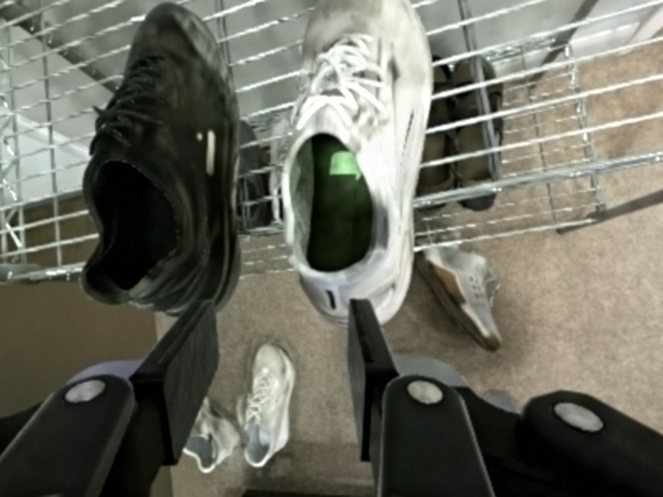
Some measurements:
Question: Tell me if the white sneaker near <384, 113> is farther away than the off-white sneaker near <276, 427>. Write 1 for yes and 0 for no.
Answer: 0

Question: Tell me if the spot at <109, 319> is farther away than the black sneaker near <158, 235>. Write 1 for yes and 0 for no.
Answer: 1

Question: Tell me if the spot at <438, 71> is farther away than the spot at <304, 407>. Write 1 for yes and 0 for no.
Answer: 0

